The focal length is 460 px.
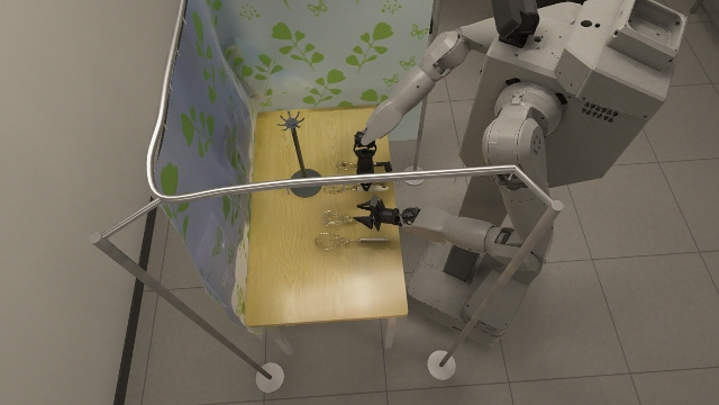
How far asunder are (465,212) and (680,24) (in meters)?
0.874

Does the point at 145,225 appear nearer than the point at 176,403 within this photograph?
No

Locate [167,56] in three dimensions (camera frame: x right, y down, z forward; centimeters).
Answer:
(-44.5, -33.8, 107.2)

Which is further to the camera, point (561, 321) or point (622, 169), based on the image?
point (622, 169)

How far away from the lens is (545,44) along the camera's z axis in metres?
1.077

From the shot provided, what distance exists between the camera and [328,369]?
7.586ft

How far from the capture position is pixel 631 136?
1.065 m

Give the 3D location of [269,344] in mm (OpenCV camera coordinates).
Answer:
(-466, 732, 2379)

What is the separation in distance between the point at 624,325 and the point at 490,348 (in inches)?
27.90

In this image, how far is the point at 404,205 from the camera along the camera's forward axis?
275.5cm

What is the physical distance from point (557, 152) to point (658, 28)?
0.353 meters

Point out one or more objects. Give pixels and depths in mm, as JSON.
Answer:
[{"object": "dark grey utensil rack", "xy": [291, 123], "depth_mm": 1614}]

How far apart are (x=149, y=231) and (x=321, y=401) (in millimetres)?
1370

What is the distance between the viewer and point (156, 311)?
8.135 ft

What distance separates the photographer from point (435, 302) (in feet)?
7.291

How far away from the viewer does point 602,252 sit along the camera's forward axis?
257.8cm

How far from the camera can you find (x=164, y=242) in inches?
105.36

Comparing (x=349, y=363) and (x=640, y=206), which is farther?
(x=640, y=206)
